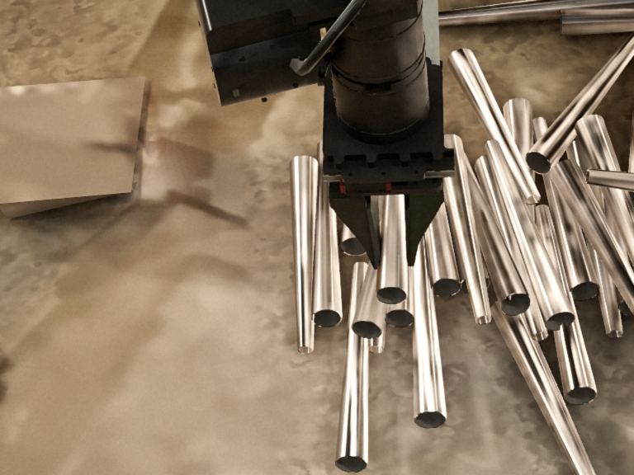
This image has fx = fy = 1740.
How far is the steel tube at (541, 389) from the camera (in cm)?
111.4
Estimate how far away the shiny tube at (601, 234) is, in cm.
118.3
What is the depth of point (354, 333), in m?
1.144
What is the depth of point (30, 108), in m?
1.305
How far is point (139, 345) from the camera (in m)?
1.173
